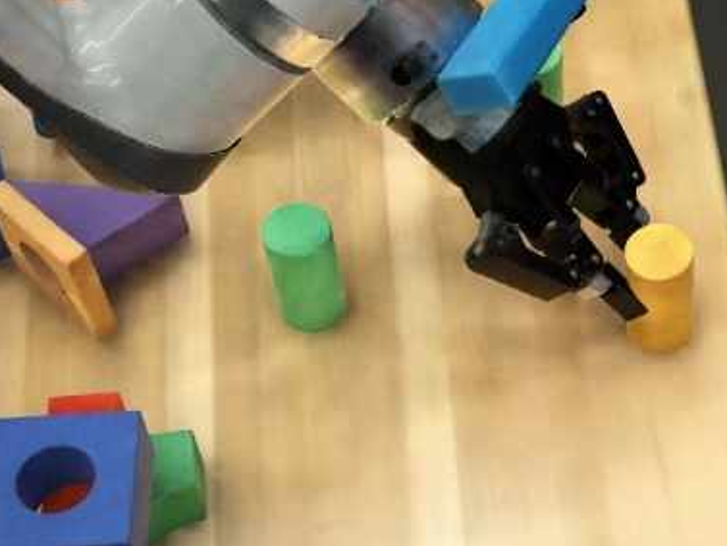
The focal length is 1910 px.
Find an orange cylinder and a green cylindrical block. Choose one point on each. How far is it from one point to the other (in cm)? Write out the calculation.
Orange cylinder: at (668, 273), depth: about 102.6 cm
Green cylindrical block: at (313, 274), depth: about 104.9 cm
Difference across the image: about 19.4 cm
Depth difference = 104.9 - 102.6 = 2.3 cm
Total distance = sqrt(difference across the image^2 + depth difference^2) = sqrt(19.4^2 + 2.3^2) = 19.5 cm
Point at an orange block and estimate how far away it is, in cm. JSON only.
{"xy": [64, 257], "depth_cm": 102.9}
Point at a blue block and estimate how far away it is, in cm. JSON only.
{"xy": [105, 462], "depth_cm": 91.8}
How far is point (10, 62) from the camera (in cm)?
85.5
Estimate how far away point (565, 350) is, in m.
1.09
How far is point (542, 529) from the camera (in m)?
1.02
